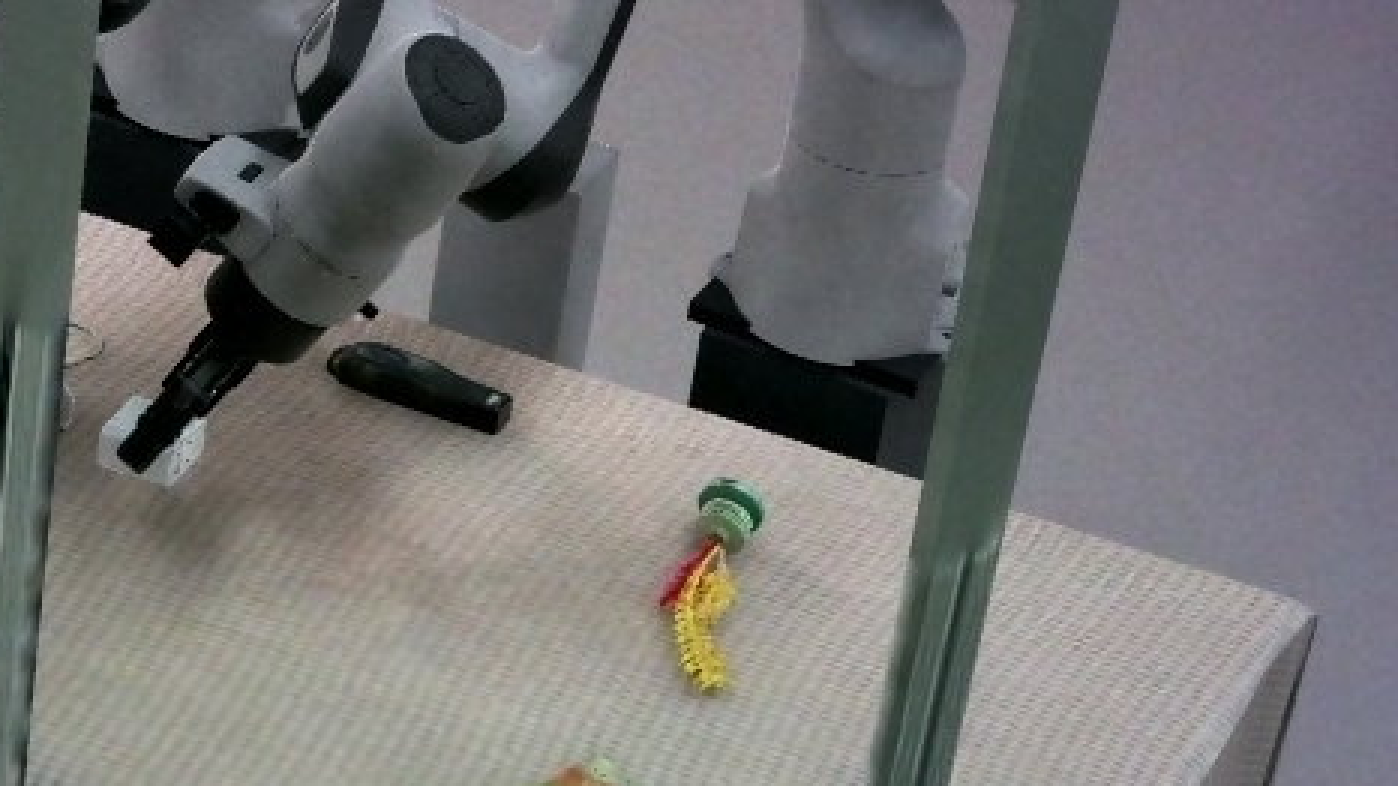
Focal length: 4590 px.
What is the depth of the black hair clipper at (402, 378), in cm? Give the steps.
True span ≈ 13.0 cm
Endpoints: (330, 354), (509, 414)
Span in the image = √((509 − 330)² + (414 − 354)²) = 189 px
Depth = focal length × true span ÷ span in the image = 4590 × 13.0 ÷ 189 = 315.7 cm
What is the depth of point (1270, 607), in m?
2.935
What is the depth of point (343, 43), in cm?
268.8
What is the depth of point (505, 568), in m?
2.862
